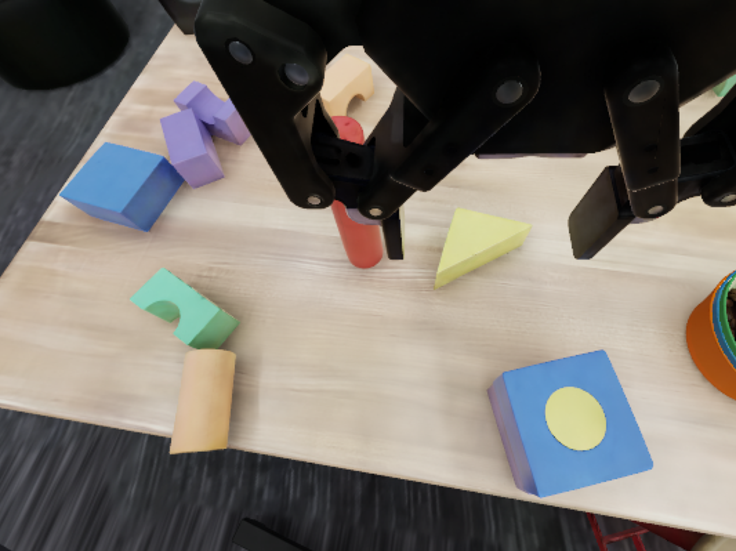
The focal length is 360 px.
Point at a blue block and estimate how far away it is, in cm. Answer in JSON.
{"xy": [122, 200], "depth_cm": 35.5}
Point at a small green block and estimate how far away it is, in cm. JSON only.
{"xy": [162, 286], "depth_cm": 31.5}
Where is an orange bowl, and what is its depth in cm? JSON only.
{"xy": [711, 365], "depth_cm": 28.9}
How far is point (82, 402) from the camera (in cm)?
31.3
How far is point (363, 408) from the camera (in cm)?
30.6
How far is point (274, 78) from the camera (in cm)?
7.0
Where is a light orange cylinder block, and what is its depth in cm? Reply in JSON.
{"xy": [206, 416], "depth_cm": 27.2}
